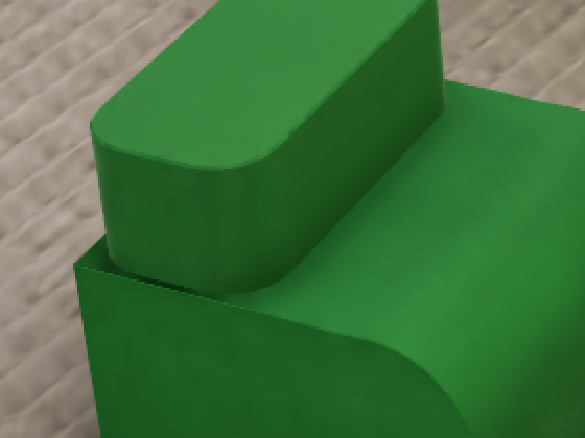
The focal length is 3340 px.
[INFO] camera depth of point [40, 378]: 50.1 centimetres.
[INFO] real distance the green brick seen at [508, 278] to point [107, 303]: 5.6 centimetres.
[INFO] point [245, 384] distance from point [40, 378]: 5.5 centimetres.
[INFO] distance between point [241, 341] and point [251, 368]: 0.4 centimetres.
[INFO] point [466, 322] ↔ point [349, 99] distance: 3.7 centimetres.
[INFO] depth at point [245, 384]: 45.7 centimetres.
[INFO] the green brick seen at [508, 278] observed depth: 45.4 centimetres.
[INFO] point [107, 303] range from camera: 46.2 centimetres.
